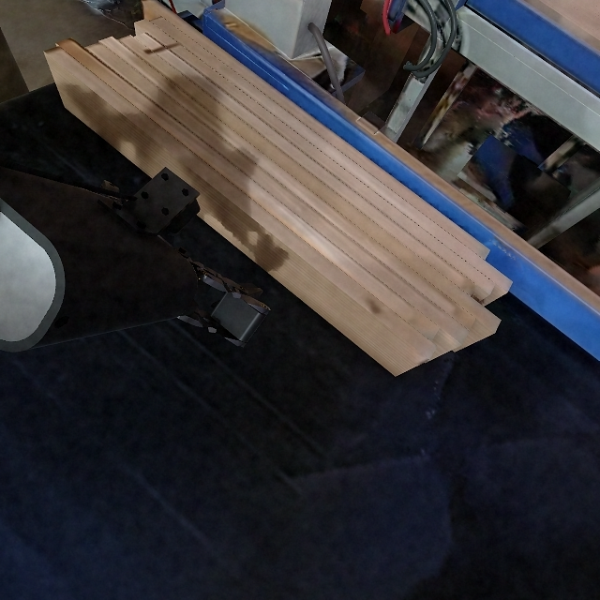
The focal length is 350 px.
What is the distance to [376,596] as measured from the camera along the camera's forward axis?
294 mm

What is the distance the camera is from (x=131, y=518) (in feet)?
0.909

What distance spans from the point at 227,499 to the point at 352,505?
0.367ft

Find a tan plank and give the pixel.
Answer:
(98, 114)

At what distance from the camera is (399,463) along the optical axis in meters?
0.346

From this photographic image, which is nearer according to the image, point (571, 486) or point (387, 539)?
point (387, 539)

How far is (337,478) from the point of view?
0.326 metres

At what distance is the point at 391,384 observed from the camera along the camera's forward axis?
0.379m

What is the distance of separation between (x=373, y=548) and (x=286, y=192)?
1.131ft

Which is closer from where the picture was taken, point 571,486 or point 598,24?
point 571,486

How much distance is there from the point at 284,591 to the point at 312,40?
0.634 metres

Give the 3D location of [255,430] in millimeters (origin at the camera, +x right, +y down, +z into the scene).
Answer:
(-41, 121, 327)

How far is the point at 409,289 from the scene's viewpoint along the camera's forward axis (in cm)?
35.6

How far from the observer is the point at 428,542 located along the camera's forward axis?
12.68 inches

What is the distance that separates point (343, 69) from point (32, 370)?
0.530m

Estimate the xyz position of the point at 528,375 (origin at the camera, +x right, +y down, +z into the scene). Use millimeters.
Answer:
(276, 91, 428)

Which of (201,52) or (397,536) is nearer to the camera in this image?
(397,536)

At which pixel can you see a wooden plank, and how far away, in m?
(386, 207), 0.397 m

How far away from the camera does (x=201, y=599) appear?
0.875ft
